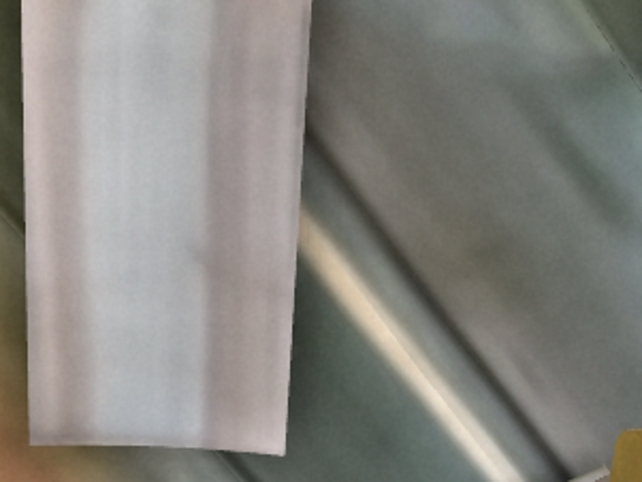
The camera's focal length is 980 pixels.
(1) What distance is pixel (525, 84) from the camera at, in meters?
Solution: 0.162m.
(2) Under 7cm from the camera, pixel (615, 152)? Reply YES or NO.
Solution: NO.
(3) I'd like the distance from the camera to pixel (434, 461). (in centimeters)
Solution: 18.2cm.
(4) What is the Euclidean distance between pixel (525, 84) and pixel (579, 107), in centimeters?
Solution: 1.0cm.
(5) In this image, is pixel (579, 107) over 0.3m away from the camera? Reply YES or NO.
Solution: NO.
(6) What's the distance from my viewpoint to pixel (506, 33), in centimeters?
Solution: 15.9cm.
